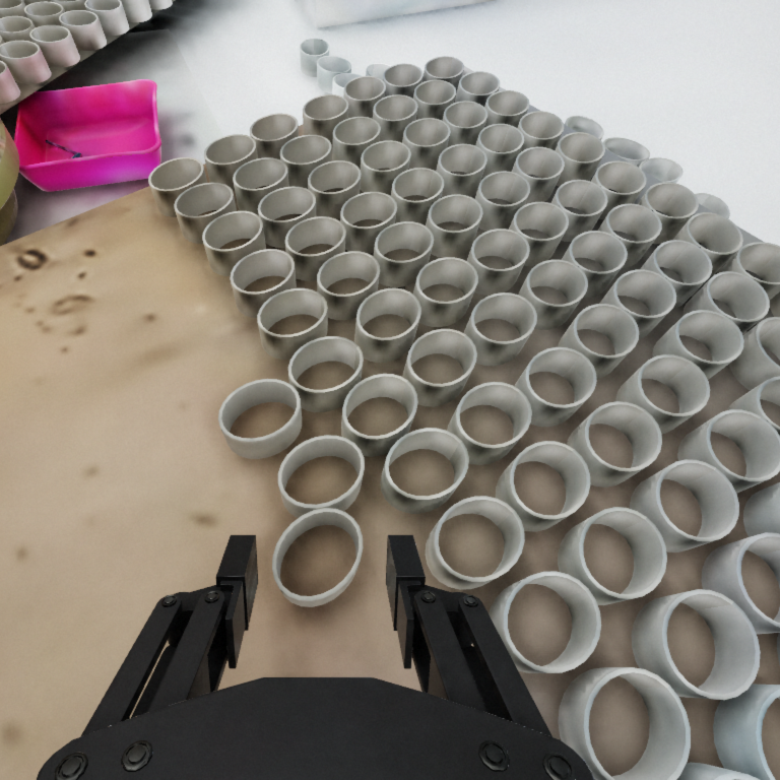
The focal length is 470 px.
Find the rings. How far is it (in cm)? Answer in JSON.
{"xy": [407, 99], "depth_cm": 31.7}
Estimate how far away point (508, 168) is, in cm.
29.4
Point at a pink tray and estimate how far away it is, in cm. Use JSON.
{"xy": [110, 122], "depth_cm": 39.3}
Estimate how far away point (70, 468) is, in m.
0.20
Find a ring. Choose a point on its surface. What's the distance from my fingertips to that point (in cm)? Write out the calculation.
Where the fingertips would meet: pixel (322, 563), depth ~ 14.5 cm
Ring: pixel (268, 262), depth ~ 24.5 cm
Ahead = object depth - fingertip depth = 24.5 - 14.5 = 10.0 cm
Right of the fingertips ~ -3.0 cm
Down from the fingertips ~ -12.1 cm
Distance = sqrt(ahead**2 + right**2 + down**2) = sqrt(10.0**2 + (-3.0)**2 + (-12.1)**2) = 16.0 cm
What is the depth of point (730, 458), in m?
0.20
